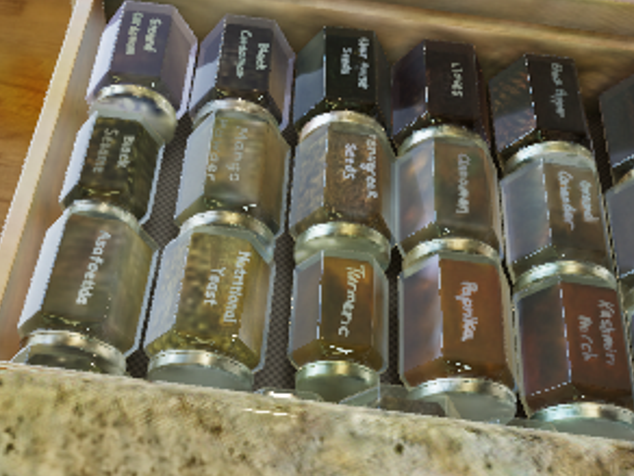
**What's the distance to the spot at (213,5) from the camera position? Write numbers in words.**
six hundred thirty-four millimetres

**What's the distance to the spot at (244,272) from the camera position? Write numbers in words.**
five hundred four millimetres

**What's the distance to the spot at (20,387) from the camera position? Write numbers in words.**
three hundred sixty millimetres

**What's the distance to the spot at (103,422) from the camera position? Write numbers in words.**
three hundred fifty-seven millimetres

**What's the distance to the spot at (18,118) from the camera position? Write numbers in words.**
one thousand five hundred eighty-five millimetres

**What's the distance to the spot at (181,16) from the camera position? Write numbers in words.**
six hundred forty-five millimetres

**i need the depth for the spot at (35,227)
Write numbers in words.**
five hundred fourteen millimetres

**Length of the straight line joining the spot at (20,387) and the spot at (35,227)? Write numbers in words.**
one hundred seventy-nine millimetres

